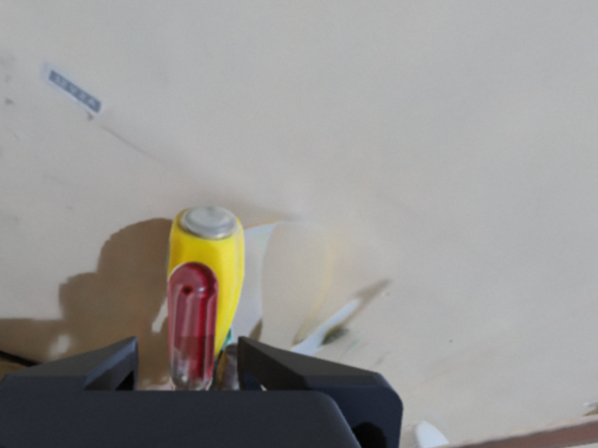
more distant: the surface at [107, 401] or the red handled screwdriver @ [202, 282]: The red handled screwdriver @ [202, 282]
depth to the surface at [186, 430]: 73 millimeters
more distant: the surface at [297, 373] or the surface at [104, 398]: The surface at [297, 373]
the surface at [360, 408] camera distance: 92 millimeters
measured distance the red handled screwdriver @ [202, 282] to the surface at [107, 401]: 76 millimeters
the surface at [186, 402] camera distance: 77 millimeters
